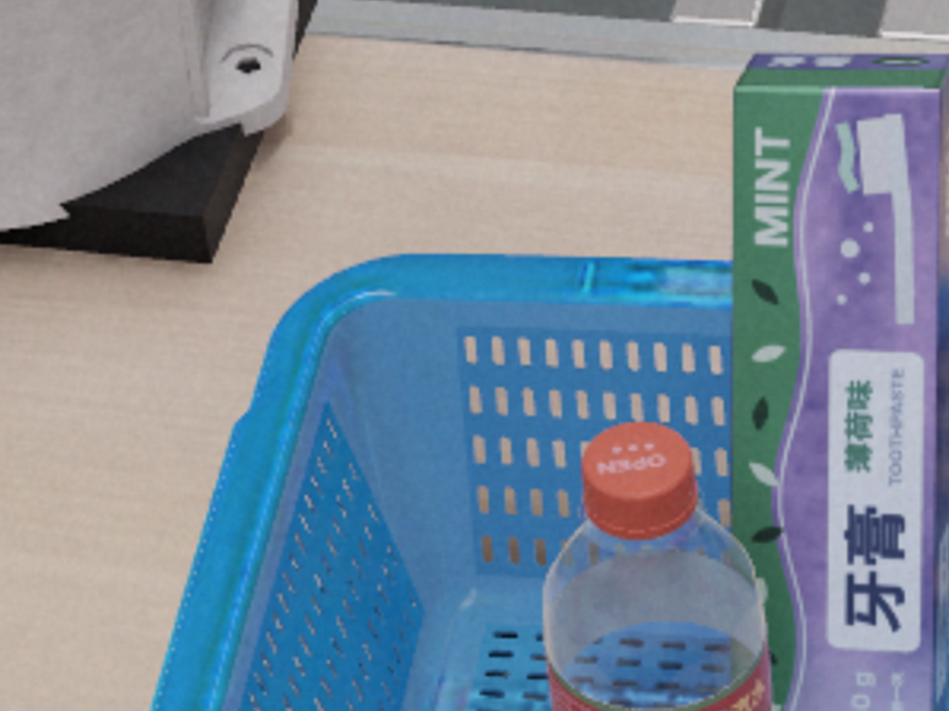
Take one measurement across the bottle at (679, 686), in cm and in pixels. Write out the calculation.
True span ≈ 5.7 cm
Edge pixels: (552, 699), (771, 678)
Span in pixels = sqrt((771 - 552)^2 + (699 - 678)^2) = 220 px
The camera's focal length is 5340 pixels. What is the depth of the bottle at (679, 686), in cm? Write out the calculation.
Distance = focal length * true span / span in pixels = 5340 * 5.7 / 220 = 138.4 cm
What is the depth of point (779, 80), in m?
1.422
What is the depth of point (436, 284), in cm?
149.9
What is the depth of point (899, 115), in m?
1.409
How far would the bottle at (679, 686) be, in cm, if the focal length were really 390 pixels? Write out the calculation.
Distance = focal length * true span / span in pixels = 390 * 5.7 / 220 = 10.1 cm
